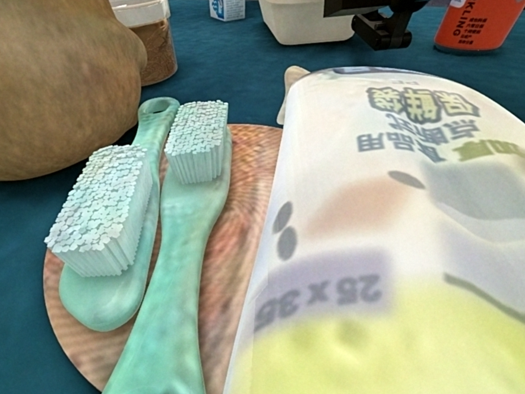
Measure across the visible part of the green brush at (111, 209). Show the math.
Real span ~ 3.5 cm
Edge pixels: (66, 201), (157, 218)
Apparent span = sqrt((157 - 66)**2 + (218 - 201)**2) = 93 px
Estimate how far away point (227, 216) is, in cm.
11.9
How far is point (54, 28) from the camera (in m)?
0.116
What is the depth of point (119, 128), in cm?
16.5
